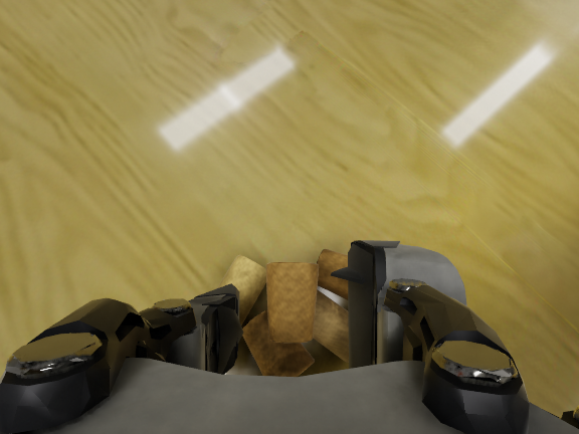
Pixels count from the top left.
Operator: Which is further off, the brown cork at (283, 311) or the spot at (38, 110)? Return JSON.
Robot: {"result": "spot at (38, 110)"}
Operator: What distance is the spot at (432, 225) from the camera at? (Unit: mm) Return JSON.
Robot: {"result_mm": 169}
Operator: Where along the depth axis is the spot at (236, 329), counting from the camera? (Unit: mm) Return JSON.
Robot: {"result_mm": 96}
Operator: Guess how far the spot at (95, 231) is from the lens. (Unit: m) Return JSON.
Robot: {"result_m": 0.178}
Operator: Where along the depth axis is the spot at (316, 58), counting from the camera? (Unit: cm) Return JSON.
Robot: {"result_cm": 21.0}
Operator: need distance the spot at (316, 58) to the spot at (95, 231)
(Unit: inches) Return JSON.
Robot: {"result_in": 6.7}
